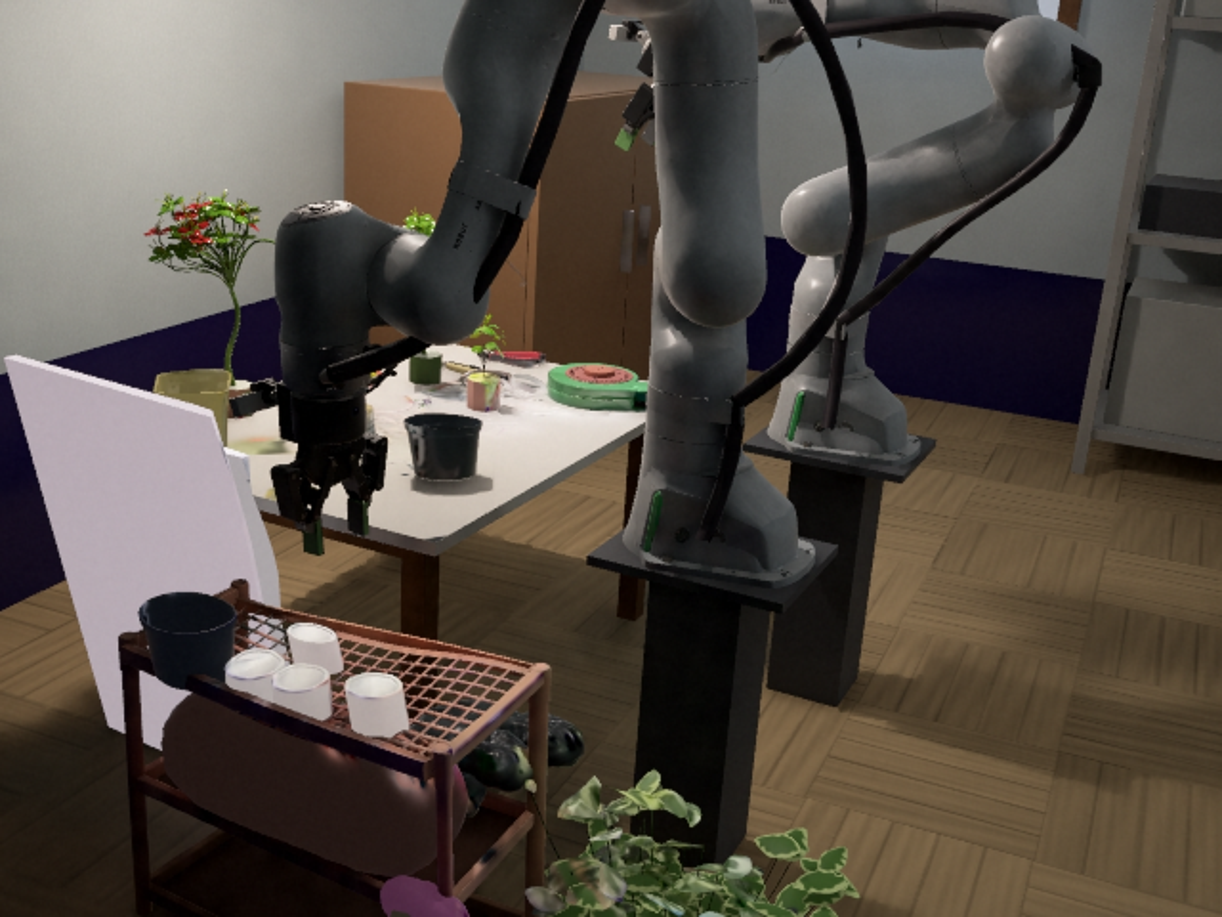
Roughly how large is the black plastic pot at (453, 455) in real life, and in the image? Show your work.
Actual size ≈ 8.8 cm
Opposite edges: (410, 447), (479, 447)
Apparent size = 479 − 410 = 69 px
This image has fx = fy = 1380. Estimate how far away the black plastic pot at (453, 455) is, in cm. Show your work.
Depth = focal length × actual size ÷ apparent size = 1380 × 8.8 ÷ 69 = 176.0 cm
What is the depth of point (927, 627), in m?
2.39
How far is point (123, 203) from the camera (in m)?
2.33
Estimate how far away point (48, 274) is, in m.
2.20
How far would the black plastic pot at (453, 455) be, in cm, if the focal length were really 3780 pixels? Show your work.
Depth = focal length × actual size ÷ apparent size = 3780 × 8.8 ÷ 69 = 482.1 cm
